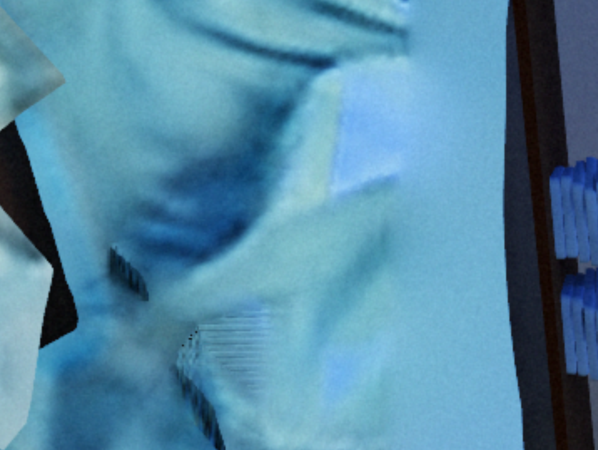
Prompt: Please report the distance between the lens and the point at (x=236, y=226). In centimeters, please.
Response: around 27.0 cm

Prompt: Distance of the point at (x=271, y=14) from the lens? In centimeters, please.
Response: around 31.0 cm

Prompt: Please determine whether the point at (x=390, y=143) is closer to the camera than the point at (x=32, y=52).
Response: no

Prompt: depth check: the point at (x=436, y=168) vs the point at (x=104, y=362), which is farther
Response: the point at (x=436, y=168)

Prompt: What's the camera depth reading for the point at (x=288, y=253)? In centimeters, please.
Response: around 27.8 cm

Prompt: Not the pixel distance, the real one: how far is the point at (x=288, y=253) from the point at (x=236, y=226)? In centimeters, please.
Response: around 2.1 cm

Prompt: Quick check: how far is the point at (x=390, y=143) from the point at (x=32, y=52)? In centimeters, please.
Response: around 14.1 cm

